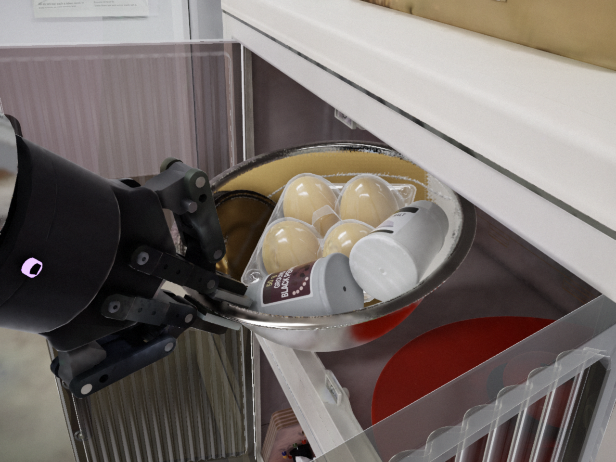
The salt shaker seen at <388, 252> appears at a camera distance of 13.3 inches.
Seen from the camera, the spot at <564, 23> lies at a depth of 10.0 inches.
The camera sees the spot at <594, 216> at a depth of 6.1 inches.
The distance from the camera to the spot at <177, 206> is 11.5 inches.
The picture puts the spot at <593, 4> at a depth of 9.4 inches.
